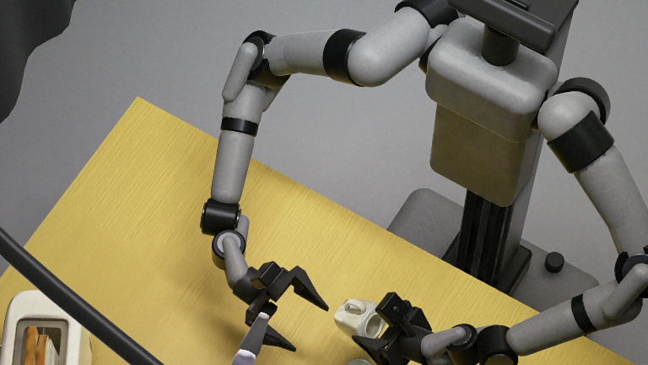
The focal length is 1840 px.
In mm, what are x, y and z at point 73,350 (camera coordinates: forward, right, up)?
(3098, -421, -282)

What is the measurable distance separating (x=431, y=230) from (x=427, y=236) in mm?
19

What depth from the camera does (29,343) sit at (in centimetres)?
306.9

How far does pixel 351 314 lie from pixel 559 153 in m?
0.504

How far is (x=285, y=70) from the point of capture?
10.188 ft

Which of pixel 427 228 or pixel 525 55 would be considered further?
pixel 427 228

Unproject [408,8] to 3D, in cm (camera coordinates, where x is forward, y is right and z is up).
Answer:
(300.5, 13.8, 28.4)

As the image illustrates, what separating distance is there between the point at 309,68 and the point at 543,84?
15.47 inches

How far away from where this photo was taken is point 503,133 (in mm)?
2991

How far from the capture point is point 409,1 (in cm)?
300.8

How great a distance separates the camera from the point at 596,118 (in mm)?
2834

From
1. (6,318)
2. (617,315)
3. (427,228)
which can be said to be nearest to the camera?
(617,315)

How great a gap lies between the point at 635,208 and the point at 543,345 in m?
0.277

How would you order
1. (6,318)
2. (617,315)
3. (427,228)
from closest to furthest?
(617,315) → (6,318) → (427,228)

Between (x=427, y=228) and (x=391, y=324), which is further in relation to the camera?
(x=427, y=228)

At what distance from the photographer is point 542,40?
2803 millimetres

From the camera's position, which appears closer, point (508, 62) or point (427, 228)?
point (508, 62)

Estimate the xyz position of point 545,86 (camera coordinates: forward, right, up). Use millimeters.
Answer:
(2930, 352, 152)

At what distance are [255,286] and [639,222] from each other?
639mm

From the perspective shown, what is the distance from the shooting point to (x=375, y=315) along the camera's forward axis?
3161 millimetres

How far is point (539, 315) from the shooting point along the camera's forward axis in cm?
295.1

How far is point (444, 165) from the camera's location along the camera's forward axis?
3.256 metres

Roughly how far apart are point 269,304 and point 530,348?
1.495 ft
